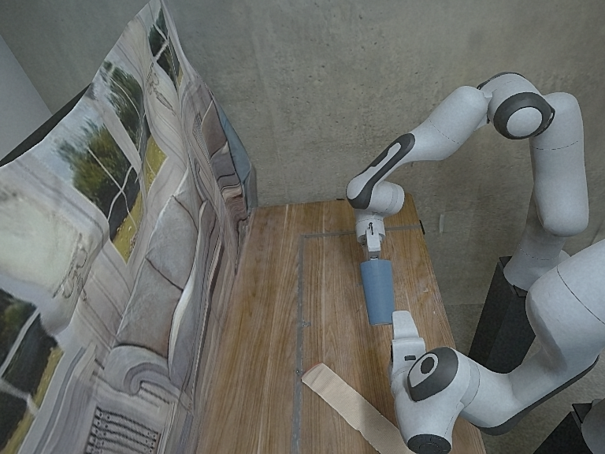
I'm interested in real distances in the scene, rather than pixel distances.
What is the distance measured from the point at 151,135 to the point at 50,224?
43.9 centimetres

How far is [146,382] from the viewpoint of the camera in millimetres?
728

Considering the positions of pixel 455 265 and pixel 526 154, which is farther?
pixel 455 265

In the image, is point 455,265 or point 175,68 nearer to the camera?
point 175,68

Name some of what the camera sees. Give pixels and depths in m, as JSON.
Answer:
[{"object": "beige cloth strip", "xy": [370, 429], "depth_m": 0.947}, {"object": "blue cup", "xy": [380, 288], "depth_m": 0.973}]

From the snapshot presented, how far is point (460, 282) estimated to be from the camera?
201.2cm

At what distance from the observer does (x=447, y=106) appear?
2.832ft

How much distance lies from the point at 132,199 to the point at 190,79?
2.064 feet

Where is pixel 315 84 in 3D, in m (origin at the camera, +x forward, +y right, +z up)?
(1.322, 0.047, 0.518)

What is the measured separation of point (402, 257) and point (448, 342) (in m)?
0.360

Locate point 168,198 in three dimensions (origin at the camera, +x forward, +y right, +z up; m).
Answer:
(0.915, -0.339, 0.073)

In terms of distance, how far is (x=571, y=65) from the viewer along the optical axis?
1.226 meters

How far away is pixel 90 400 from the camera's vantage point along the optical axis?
0.592 m

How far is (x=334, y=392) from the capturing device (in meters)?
1.031

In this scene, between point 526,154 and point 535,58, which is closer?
point 535,58

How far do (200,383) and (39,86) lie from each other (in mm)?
1269

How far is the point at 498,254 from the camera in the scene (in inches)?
72.87

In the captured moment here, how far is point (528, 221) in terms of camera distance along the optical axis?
1080mm
